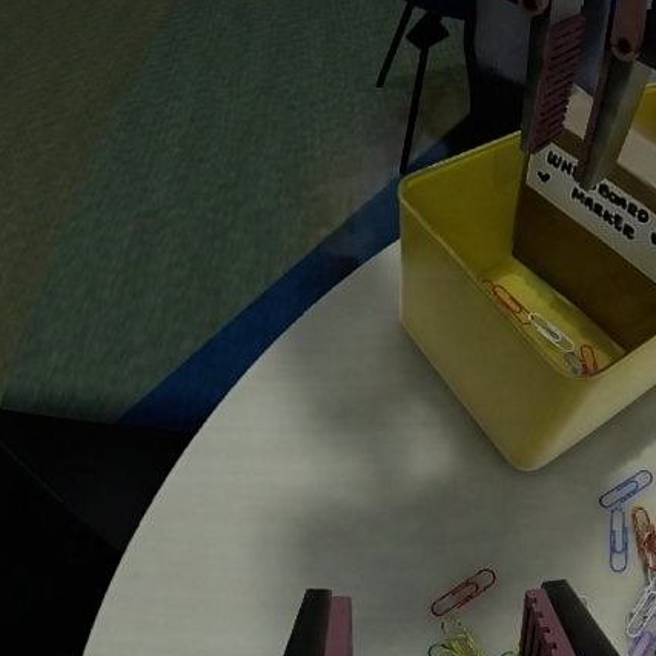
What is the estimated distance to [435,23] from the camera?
1.25 m

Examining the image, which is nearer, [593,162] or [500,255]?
[593,162]

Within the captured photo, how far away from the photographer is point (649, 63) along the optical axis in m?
0.16

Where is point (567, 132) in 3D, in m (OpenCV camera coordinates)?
(0.118, -0.094, 0.281)

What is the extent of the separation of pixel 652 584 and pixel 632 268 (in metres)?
0.16

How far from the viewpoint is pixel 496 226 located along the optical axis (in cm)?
34.5

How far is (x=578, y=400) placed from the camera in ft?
0.76

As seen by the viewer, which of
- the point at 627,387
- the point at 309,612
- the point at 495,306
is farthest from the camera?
the point at 627,387

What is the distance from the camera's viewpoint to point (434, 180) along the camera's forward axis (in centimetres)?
29.1

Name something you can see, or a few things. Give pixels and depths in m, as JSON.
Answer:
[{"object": "yellow plastic box", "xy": [529, 398], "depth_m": 0.249}]

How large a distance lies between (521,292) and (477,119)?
465 millimetres

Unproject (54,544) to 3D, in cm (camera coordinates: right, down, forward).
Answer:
(-18.3, 15.1, 38.2)

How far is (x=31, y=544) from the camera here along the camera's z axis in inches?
13.84

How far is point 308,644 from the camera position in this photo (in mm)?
80

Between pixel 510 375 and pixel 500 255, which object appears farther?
pixel 500 255

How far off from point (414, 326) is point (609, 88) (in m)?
0.18

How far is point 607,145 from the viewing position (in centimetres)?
19.8

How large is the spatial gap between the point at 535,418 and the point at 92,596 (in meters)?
0.36
